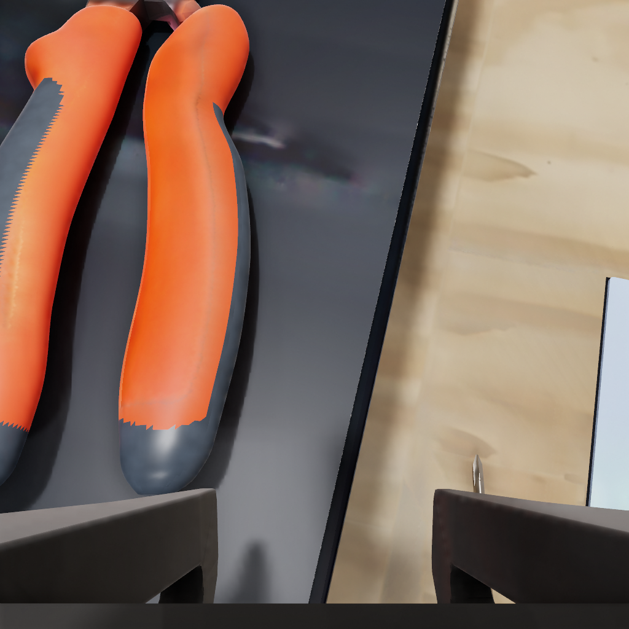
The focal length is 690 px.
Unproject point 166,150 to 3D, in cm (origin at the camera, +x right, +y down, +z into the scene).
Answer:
(-3.7, -4.1, 17.3)

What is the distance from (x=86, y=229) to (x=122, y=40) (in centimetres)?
5.5

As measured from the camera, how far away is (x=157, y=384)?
0.476 feet

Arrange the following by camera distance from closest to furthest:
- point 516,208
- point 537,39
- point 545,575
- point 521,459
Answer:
point 545,575 → point 521,459 → point 516,208 → point 537,39

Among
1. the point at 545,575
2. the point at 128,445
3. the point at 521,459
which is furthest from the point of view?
the point at 521,459

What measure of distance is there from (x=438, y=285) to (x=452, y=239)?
0.100ft

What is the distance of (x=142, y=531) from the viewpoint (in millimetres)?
69

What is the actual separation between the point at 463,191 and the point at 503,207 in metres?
0.025

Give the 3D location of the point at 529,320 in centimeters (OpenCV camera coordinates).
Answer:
(11.6, 0.3, 37.0)

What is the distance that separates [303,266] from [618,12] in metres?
0.388

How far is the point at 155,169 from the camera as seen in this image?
0.173m

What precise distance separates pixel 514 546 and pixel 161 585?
39 mm

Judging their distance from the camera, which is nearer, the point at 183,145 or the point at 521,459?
the point at 183,145

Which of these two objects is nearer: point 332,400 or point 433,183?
point 332,400

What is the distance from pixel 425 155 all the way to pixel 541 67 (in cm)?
10.3

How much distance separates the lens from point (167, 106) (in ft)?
0.588

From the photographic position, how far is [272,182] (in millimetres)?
194

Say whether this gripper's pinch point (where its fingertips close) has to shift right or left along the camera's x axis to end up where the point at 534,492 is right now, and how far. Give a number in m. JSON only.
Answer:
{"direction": "right", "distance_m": 0.106}

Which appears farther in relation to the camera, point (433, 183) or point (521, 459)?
point (433, 183)

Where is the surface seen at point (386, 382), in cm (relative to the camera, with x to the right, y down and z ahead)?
(3.7, 3.6, 35.7)

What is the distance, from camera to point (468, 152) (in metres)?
0.413

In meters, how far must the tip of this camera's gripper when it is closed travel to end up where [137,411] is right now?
0.052

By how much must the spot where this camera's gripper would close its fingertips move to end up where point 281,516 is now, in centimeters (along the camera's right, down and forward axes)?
(-0.9, 1.2, 4.6)

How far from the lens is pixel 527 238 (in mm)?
390

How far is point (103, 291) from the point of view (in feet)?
0.595

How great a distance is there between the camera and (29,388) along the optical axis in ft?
0.492

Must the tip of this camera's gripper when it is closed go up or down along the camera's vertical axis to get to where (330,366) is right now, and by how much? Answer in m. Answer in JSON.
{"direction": "up", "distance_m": 0.022}
